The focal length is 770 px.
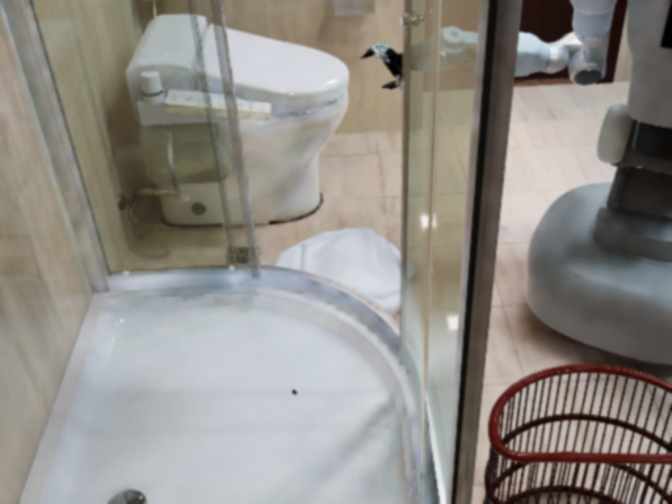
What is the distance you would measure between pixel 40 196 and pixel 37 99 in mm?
224

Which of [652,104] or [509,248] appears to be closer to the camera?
[652,104]

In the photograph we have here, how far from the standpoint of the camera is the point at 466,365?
1184mm

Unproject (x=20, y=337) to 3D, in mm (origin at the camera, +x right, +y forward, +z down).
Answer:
(-678, 1653, 185)

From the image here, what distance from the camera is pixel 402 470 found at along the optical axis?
167.4 centimetres

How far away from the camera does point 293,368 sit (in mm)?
1954

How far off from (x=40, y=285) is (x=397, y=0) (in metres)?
1.674

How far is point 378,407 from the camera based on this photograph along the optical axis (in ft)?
6.019

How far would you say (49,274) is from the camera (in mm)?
1832

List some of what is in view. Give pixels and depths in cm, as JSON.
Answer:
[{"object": "hamper", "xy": [663, 460], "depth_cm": 129.3}, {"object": "glass shower door", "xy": [421, 32], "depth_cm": 119.2}]

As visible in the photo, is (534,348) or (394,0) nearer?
(534,348)

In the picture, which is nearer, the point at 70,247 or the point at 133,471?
the point at 133,471

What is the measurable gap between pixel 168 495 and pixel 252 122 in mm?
1131

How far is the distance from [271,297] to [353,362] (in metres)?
0.310

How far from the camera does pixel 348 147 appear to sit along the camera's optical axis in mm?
3011

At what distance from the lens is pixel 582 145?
2.944m

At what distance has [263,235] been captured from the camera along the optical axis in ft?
8.420

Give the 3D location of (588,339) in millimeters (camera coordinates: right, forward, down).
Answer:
(655, 1994, 226)
